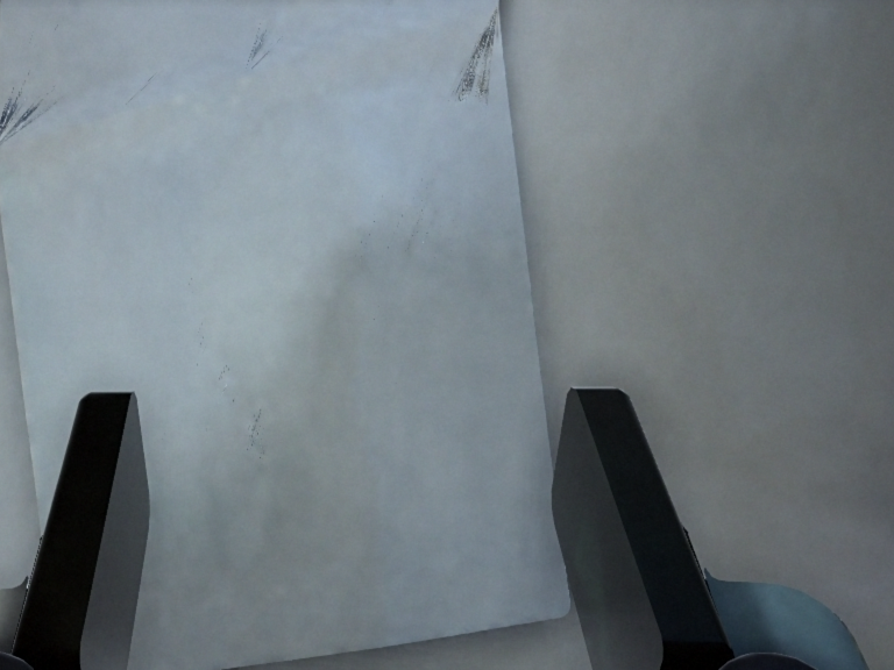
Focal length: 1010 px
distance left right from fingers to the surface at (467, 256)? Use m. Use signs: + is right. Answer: 0.019
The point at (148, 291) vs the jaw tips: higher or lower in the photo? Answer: higher
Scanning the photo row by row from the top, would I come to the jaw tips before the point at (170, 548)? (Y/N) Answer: Y
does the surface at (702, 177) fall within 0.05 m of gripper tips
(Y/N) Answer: N
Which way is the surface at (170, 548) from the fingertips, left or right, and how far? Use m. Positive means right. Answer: -0.027
